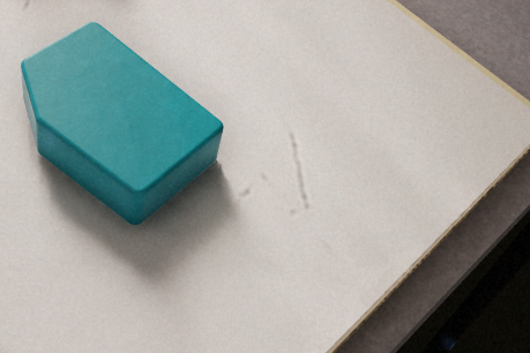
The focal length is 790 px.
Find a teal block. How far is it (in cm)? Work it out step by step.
Location: (135, 165)
Opposite edges: (28, 56), (188, 183)
Span in the image = √((188 − 28)² + (183 − 56)²) = 204 px
Physical span ≈ 6.2 cm
Depth = focal length × physical span / span in the image = 790 × 6.2 / 204 = 24.0 cm
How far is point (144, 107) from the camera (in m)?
0.243
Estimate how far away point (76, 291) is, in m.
0.221
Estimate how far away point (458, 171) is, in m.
0.283
